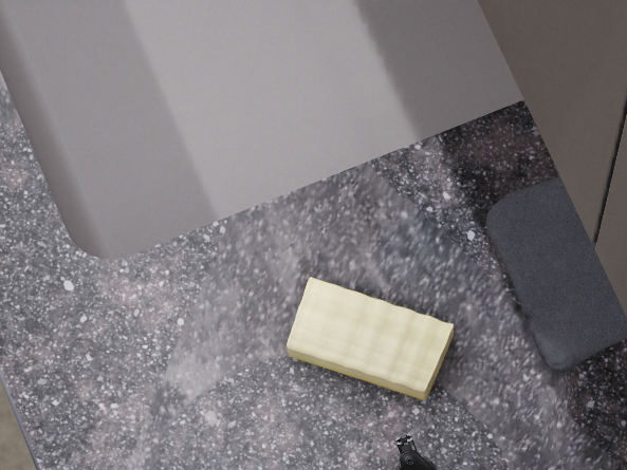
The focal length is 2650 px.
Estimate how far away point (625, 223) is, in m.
1.247
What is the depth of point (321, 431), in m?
1.886
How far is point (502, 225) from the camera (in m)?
1.930
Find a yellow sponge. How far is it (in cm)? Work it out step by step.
Location: (366, 333)
Opposite edges: (296, 315), (441, 362)
Apparent size = √((441 - 296)² + (362 - 315)²) = 152 px
Physical size ≈ 10.9 cm
Distance from the camera = focal length · physical size / apparent size = 2650 · 10.9 / 152 = 190.0 cm
